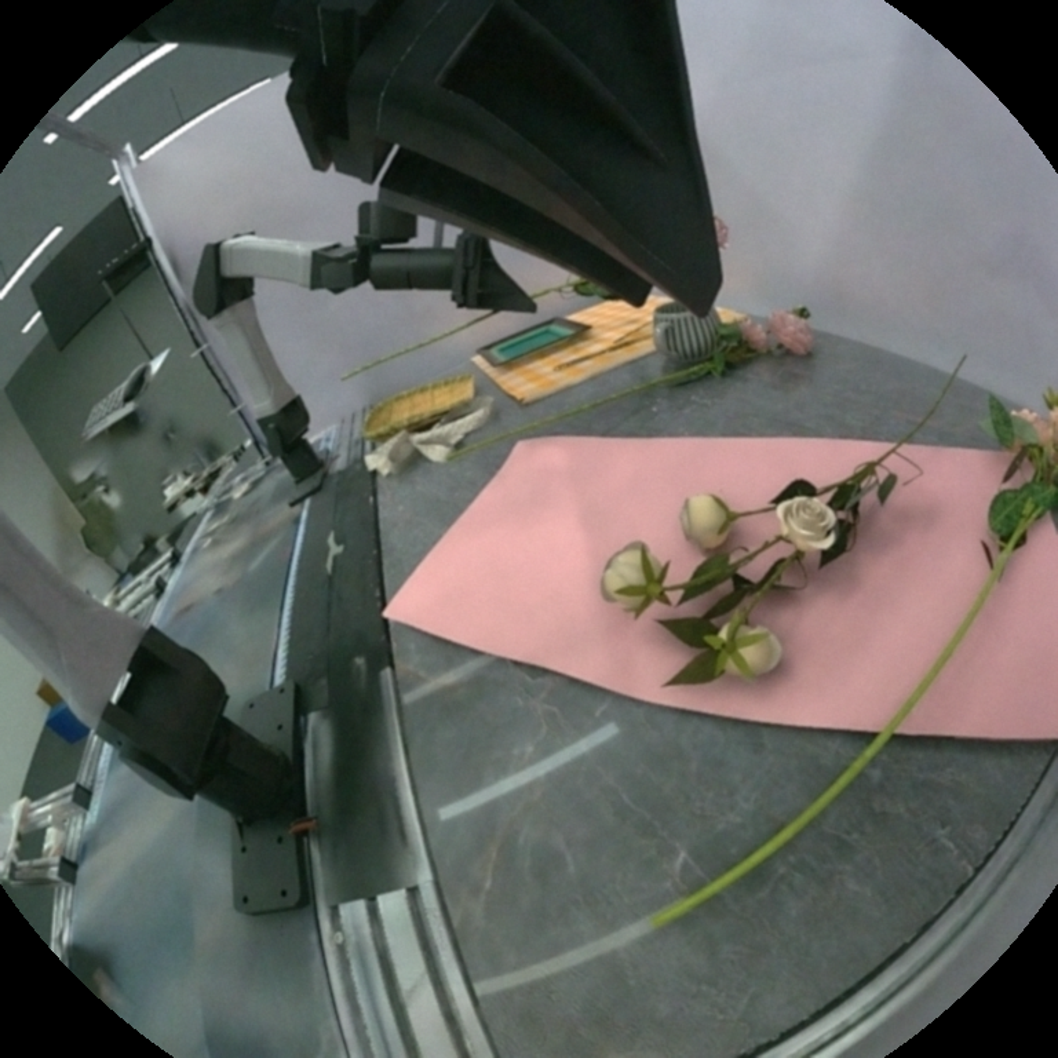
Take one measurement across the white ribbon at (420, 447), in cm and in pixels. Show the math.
Physical span ≈ 19.1 cm
Edges: (377, 468), (495, 413)
Span in pixels = √((495 − 377)² + (468 − 413)²) = 130 px
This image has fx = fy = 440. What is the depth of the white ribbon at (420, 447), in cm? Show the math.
Distance = focal length × physical span / span in pixels = 440 × 19.1 / 130 = 64.6 cm
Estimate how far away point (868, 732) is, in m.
0.164
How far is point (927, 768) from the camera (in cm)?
13.2
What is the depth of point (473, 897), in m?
0.172
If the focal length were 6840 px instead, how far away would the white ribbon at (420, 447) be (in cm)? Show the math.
Distance = focal length × physical span / span in pixels = 6840 × 19.1 / 130 = 1005.0 cm
